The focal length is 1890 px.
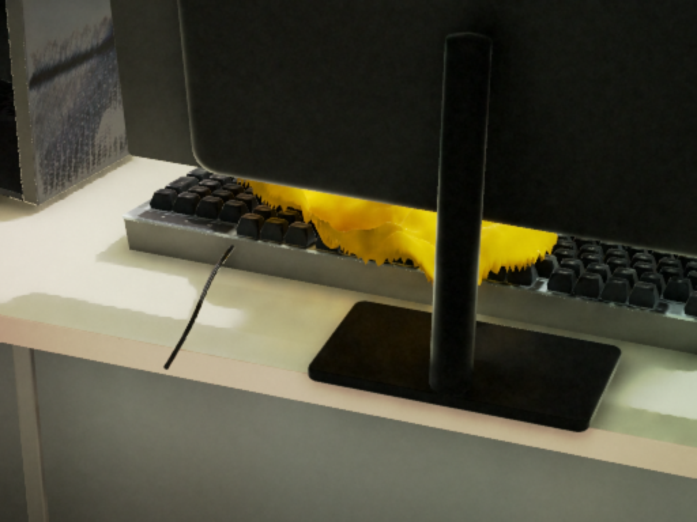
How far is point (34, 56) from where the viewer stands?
4.596 feet

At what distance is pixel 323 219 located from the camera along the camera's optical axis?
52.81 inches

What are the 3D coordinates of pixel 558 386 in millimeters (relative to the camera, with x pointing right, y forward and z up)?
(135, 1214, -81)

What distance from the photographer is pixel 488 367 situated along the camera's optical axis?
1235mm

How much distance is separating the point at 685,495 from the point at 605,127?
24.5 cm

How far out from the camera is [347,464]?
128.6 cm

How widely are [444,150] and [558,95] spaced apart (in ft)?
0.253

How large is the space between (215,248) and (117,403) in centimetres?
13.3

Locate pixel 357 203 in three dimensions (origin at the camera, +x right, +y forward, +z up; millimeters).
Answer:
(6, 1339, 41)

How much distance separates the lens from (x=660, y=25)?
43.10 inches

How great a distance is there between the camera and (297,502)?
4.319ft

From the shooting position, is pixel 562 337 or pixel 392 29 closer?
pixel 392 29

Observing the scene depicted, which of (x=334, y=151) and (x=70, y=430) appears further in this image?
(x=70, y=430)

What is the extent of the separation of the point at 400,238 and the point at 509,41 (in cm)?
19.3

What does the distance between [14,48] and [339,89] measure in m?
0.313

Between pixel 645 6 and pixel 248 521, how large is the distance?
0.480 metres

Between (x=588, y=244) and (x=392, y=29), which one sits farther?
(x=588, y=244)

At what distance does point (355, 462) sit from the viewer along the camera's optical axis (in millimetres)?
1283

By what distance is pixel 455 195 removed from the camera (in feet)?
3.770

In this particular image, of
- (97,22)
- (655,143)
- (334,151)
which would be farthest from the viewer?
(97,22)

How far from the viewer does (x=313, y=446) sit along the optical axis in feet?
4.231

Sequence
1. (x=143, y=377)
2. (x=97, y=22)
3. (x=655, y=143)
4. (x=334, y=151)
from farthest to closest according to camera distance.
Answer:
(x=97, y=22)
(x=143, y=377)
(x=334, y=151)
(x=655, y=143)

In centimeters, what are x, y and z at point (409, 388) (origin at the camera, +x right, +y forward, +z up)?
(3.9, 121.3, -8.2)
